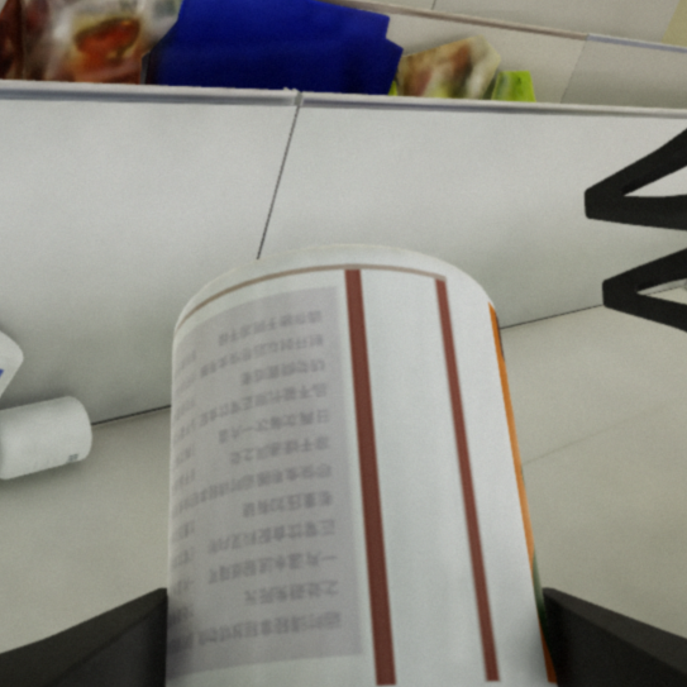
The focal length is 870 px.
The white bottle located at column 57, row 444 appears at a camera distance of 0.63 meters.
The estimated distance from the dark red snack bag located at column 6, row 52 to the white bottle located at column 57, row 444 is 0.41 meters.
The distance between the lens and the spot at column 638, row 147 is 1.04 meters.
